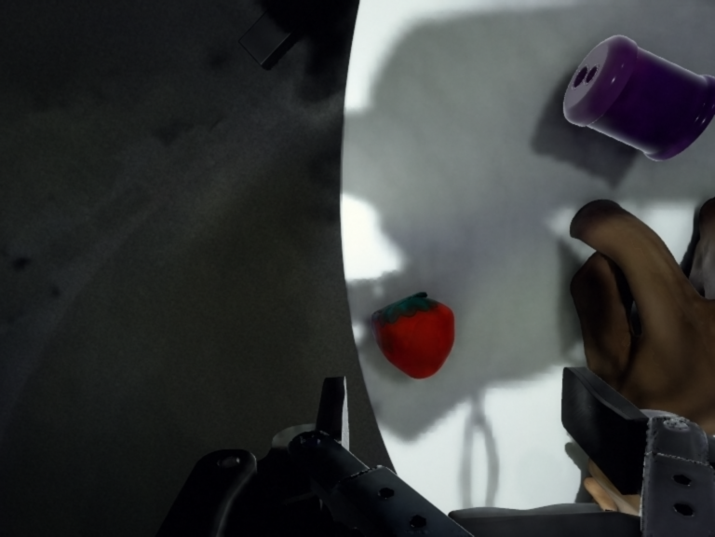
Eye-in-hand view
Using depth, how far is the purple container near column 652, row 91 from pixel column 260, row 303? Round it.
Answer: About 91cm
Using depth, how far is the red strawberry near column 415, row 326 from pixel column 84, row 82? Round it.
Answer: About 100cm
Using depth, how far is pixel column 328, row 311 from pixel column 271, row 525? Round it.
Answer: About 95cm
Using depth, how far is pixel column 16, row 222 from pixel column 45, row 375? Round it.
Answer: About 36cm
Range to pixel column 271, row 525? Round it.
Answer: About 10cm
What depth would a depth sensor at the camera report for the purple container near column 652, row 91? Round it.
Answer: About 23cm
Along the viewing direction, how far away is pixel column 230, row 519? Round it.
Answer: About 10cm
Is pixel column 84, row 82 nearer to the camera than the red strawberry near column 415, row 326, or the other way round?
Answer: The red strawberry near column 415, row 326
